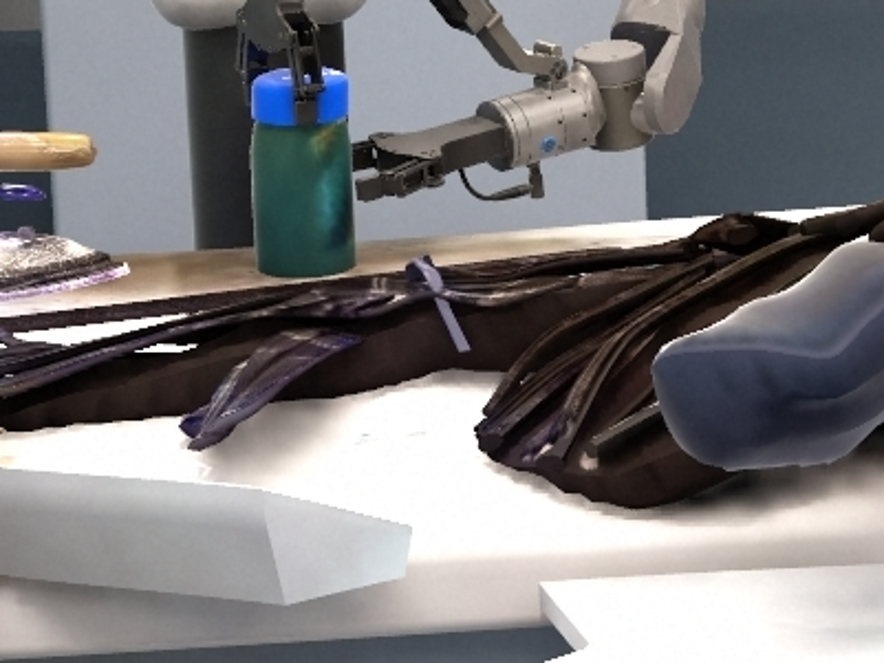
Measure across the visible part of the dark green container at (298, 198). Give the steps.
Actual size ≈ 7.7 cm
Opposite edges: (251, 201), (352, 196)
Apparent size = sqrt((352 - 251)^2 + (201 - 196)^2) = 101 px
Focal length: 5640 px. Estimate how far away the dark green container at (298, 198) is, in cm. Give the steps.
Depth = focal length * actual size / apparent size = 5640 * 7.7 / 101 = 430.0 cm
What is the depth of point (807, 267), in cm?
391.0
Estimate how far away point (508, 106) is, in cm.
441.7
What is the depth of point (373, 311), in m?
4.00
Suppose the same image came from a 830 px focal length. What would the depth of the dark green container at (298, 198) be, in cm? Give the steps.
Depth = focal length * actual size / apparent size = 830 * 7.7 / 101 = 63.3 cm
